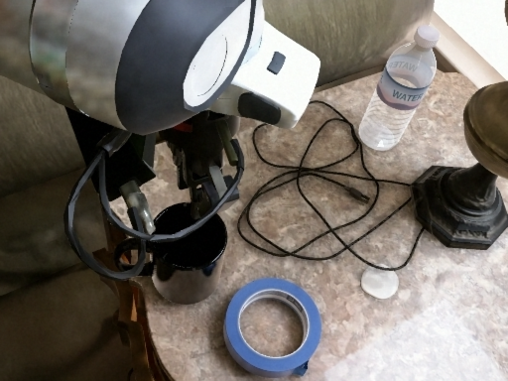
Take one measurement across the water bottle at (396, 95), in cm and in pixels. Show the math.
Actual size ≈ 6.0 cm
Edges: (377, 85), (417, 106)
Size in the image = √((417 − 377)² + (106 − 85)²) = 45 px
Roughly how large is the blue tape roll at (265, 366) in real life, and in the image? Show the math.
Actual size ≈ 11.0 cm
Edges: (256, 374), (288, 280)
Size in the image = √((288 − 256)² + (374 − 280)²) = 99 px
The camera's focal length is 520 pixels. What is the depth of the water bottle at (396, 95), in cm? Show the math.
Depth = focal length × actual size ÷ size in the image = 520 × 6.0 ÷ 45 = 69.3 cm
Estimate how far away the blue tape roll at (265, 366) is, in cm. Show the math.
Depth = focal length × actual size ÷ size in the image = 520 × 11.0 ÷ 99 = 57.8 cm
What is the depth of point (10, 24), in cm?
23.4
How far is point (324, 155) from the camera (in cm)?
76.1
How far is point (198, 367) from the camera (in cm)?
56.9
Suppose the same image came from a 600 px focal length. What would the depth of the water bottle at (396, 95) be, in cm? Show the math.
Depth = focal length × actual size ÷ size in the image = 600 × 6.0 ÷ 45 = 80.0 cm
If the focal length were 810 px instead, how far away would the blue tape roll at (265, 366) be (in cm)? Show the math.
Depth = focal length × actual size ÷ size in the image = 810 × 11.0 ÷ 99 = 90.0 cm
